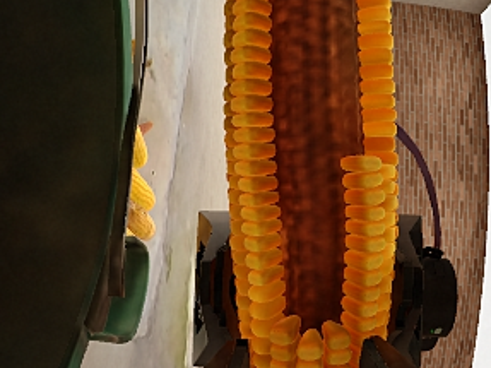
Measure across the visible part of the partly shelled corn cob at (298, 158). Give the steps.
Physical size ≈ 4.5 cm
Edge pixels: (226, 162), (396, 154)
Size in pixels = √((396 - 226)² + (162 - 154)²) = 170 px
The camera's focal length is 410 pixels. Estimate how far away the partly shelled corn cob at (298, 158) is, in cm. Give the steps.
Depth = focal length × physical size / size in pixels = 410 × 4.5 / 170 = 10.9 cm
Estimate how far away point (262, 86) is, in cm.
9.8
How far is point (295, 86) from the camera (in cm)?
9.7
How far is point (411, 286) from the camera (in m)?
0.100
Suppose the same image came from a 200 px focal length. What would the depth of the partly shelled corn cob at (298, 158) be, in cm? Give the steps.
Depth = focal length × physical size / size in pixels = 200 × 4.5 / 170 = 5.3 cm
